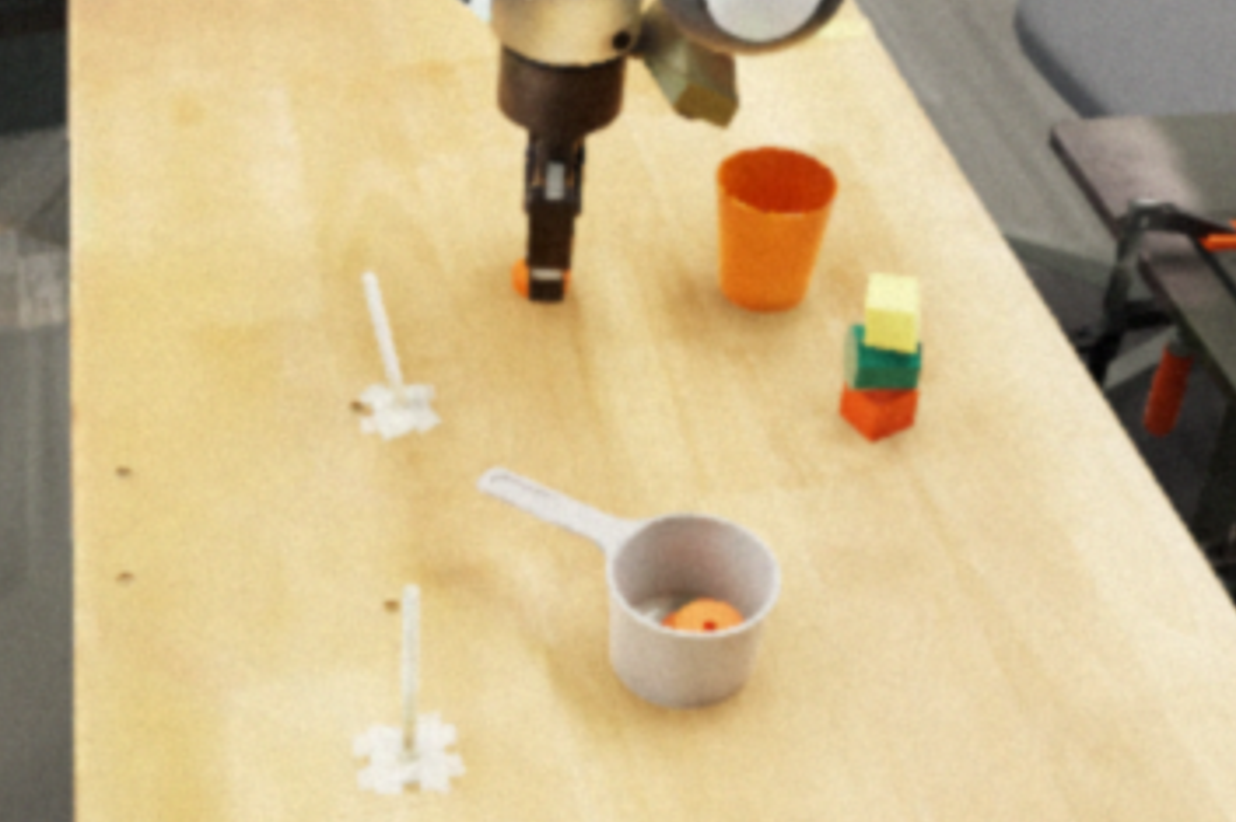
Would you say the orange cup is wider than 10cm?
No.
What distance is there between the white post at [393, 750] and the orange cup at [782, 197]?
47.1cm.
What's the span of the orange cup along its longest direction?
10.5cm.
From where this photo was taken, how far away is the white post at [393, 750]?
97.3cm.
